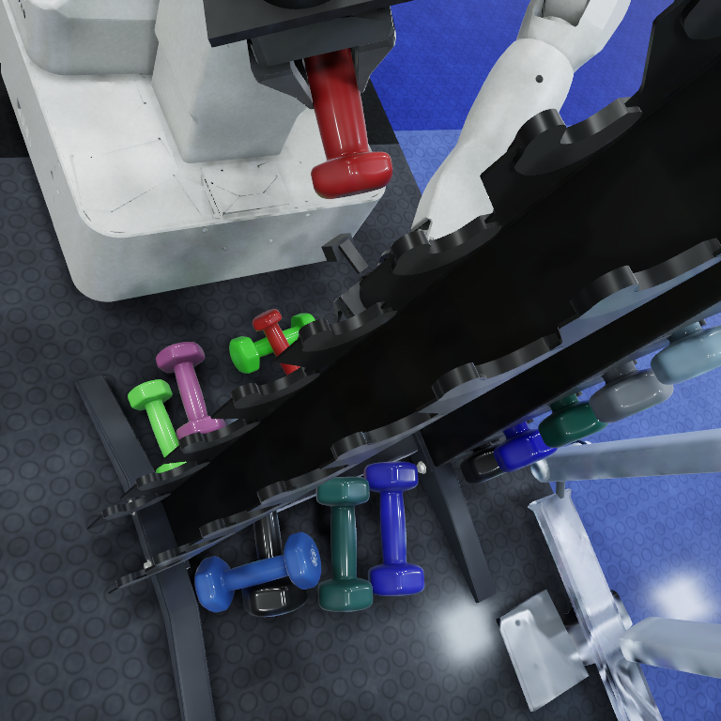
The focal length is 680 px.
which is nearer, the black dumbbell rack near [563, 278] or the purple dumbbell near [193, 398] The black dumbbell rack
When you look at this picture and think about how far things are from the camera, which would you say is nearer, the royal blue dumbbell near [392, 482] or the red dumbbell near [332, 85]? The red dumbbell
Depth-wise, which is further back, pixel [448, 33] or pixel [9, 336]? Pixel [448, 33]
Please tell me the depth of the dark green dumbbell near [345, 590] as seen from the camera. Around 1004 mm
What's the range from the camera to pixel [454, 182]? Around 844 mm
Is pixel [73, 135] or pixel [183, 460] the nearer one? Pixel [183, 460]
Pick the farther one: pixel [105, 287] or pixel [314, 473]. Pixel [105, 287]
